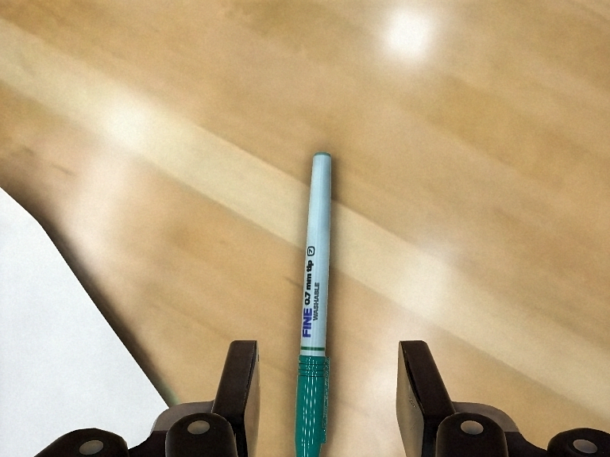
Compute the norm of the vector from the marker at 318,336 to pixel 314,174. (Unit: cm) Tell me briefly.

roughly 7.0 cm

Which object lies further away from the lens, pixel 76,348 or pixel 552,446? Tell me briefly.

Looks like pixel 76,348.

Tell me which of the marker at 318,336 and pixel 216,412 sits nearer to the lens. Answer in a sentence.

Pixel 216,412 is closest.

